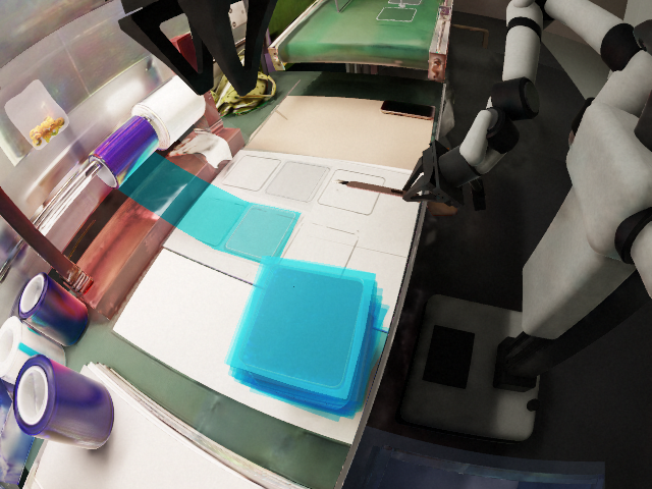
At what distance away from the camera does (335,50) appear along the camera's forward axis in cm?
70.2

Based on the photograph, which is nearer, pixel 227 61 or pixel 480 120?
pixel 227 61

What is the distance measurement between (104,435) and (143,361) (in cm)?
16.0

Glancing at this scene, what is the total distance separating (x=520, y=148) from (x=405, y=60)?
166.4 centimetres

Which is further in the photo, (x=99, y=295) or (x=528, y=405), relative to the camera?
(x=528, y=405)

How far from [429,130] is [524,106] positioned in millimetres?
424

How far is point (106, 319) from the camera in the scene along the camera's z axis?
0.515m

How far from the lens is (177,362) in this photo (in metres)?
0.448

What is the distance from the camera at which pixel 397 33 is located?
68.2cm

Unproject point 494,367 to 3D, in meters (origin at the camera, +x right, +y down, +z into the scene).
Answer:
(0.560, 0.408, 0.864)

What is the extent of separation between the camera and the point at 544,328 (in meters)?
0.451

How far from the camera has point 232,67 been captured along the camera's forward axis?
0.476 feet

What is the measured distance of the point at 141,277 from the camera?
57.0cm

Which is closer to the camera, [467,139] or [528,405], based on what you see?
[467,139]

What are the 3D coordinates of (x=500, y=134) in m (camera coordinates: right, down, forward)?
(0.243, -0.152, 0.363)

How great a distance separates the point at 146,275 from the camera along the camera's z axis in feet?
1.856

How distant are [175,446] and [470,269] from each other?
132.8 centimetres
